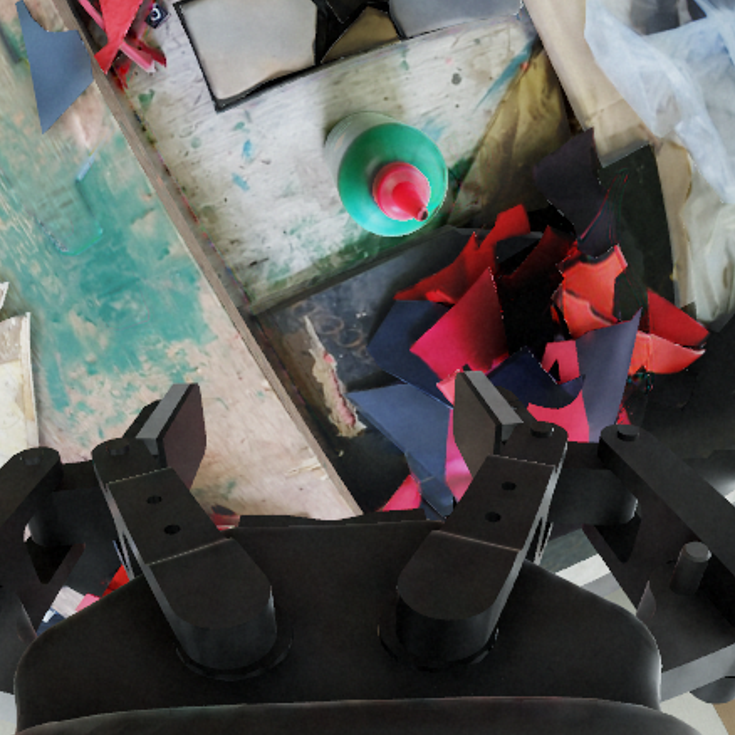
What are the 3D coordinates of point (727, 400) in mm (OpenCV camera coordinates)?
(315, 39, 394)

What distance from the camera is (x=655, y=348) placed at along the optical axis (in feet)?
1.133

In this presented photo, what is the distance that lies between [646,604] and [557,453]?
0.036m

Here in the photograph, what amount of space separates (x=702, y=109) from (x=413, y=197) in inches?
8.91

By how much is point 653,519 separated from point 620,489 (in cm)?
1.9

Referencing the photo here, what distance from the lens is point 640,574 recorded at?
3.43 inches

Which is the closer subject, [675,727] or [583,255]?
[675,727]

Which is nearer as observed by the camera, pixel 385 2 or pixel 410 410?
pixel 385 2

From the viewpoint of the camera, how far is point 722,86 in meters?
0.247

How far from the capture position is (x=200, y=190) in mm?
300

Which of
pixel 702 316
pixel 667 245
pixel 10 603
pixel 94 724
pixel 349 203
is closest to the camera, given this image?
pixel 94 724

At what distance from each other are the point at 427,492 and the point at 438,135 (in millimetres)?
273

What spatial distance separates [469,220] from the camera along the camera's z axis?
0.332 metres

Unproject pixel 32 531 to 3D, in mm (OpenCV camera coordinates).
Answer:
(-70, 38, 95)

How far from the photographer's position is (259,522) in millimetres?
85

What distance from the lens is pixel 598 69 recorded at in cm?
27.3

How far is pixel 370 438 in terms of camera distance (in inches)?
15.81

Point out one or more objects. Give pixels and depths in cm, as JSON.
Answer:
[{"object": "blue-grey offcut", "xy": [59, 79], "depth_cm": 20.6}, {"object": "pale sharpening stone", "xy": [239, 52], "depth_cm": 23.3}]
